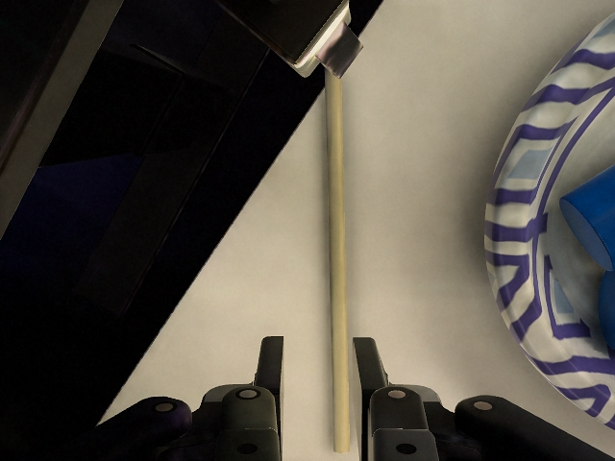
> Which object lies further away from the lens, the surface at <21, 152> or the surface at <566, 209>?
surface at <566, 209>
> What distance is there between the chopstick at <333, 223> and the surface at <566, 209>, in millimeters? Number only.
80
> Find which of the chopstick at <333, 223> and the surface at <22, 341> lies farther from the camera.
surface at <22, 341>
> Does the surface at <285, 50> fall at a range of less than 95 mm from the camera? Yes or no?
No.
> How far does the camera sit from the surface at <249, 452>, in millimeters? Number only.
130
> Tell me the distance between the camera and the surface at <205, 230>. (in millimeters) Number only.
1021
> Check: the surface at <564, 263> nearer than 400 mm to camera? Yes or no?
Yes.
